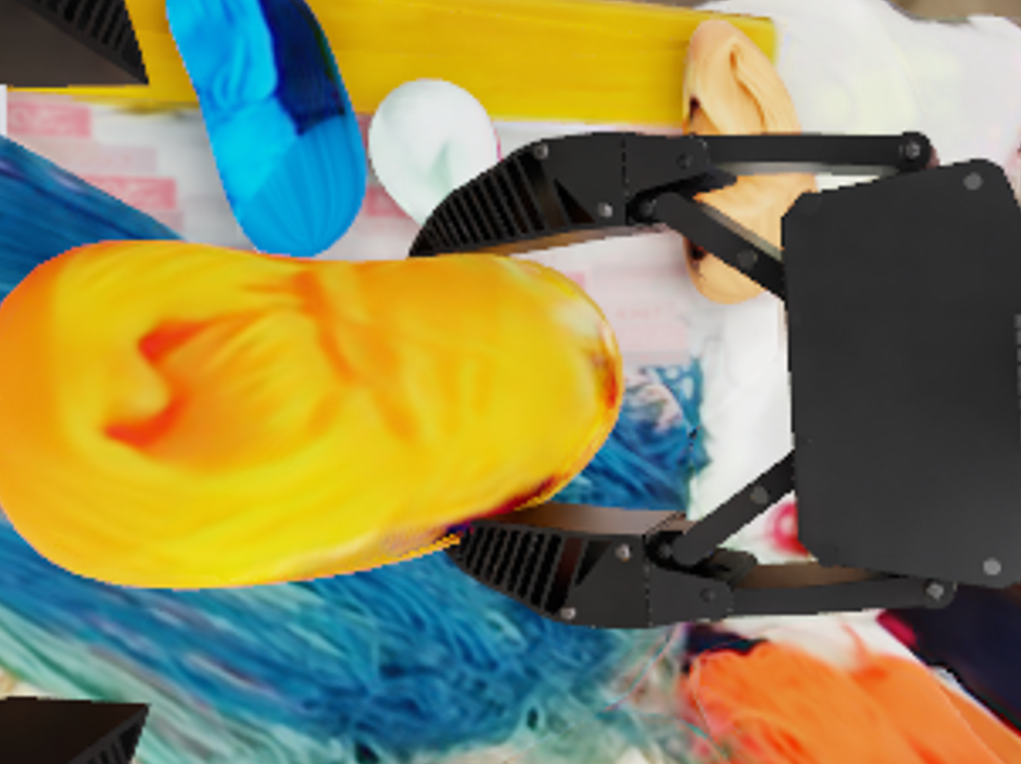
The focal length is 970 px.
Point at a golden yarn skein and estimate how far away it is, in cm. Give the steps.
Pixel: (427, 403)
Opposite edges: (299, 256), (299, 580)
Size in pixels = 580 - 256 = 324 px
Physical size ≈ 7.4 cm
Depth = focal length * physical size / size in pixels = 970 * 7.4 / 324 = 22.2 cm
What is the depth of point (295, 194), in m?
0.387
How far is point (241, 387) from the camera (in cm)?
20.9
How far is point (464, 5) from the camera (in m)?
0.460
